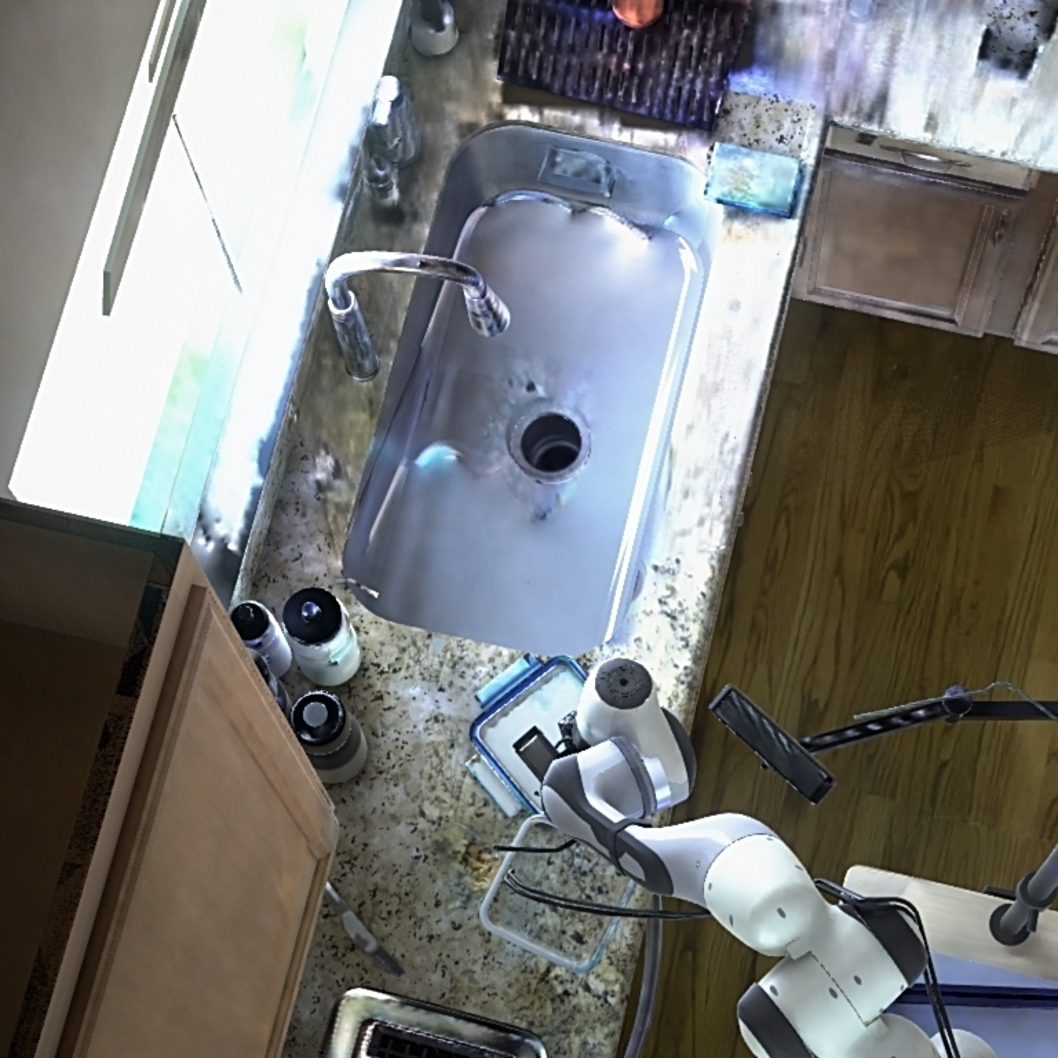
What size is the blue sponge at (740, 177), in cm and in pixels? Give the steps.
Physical span ≈ 12.6 cm
Edges: (709, 170), (798, 190)
Apparent span = √((798 - 709)² + (190 - 170)²) = 91 px
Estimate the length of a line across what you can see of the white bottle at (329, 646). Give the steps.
Physical span ≈ 8.3 cm
Edges: (297, 661), (356, 634)
Apparent span = √((356 - 297)² + (661 - 634)²) = 65 px
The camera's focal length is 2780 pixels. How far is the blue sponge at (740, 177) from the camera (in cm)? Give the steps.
Depth = focal length · physical span / apparent span = 2780 · 12.6 / 91 = 384.9 cm
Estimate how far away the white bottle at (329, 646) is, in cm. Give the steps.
Depth = focal length · physical span / apparent span = 2780 · 8.3 / 65 = 355.0 cm
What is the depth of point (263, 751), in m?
2.53
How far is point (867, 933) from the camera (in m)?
2.94
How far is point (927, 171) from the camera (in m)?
4.11
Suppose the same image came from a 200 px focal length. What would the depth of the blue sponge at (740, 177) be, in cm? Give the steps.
Depth = focal length · physical span / apparent span = 200 · 12.6 / 91 = 27.7 cm
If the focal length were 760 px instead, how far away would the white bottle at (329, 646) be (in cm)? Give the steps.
Depth = focal length · physical span / apparent span = 760 · 8.3 / 65 = 97.0 cm
